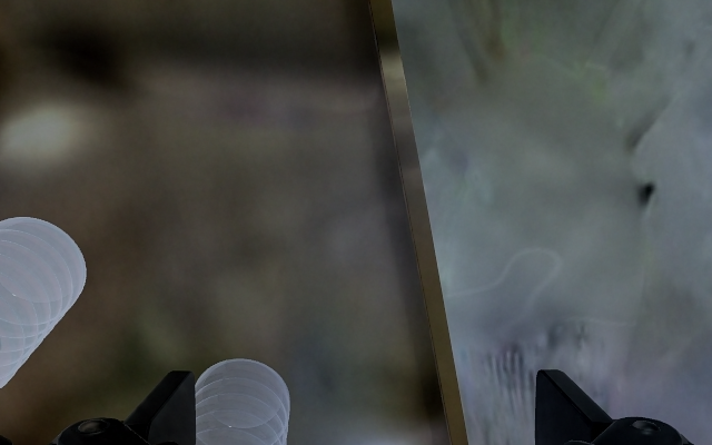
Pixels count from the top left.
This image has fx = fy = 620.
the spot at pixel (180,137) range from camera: 34.3 cm.
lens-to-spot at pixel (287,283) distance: 37.6 cm.
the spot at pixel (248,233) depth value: 36.4 cm.
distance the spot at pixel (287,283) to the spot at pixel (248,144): 8.8 cm.
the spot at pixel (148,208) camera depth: 35.7 cm.
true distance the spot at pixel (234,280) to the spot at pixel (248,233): 3.3 cm.
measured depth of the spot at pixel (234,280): 37.5 cm.
